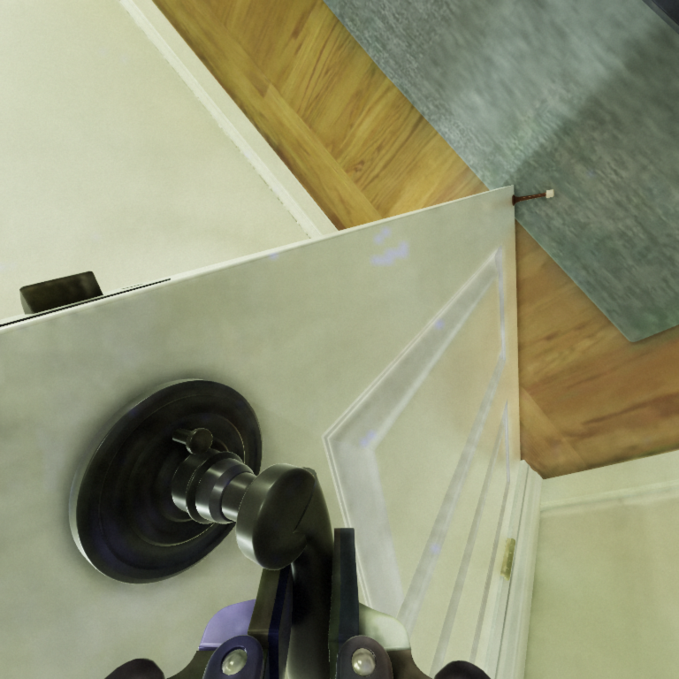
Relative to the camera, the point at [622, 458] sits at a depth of 89.4 cm.
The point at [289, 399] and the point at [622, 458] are 111.2 cm apart.
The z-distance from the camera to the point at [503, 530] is 77.3 cm.
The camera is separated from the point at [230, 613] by 8.6 cm.
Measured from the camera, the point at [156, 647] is 11.2 cm away.
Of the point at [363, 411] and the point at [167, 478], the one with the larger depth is the point at [363, 411].
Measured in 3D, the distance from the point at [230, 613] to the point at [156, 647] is 5.4 cm.
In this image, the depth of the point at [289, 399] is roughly 16.2 cm.
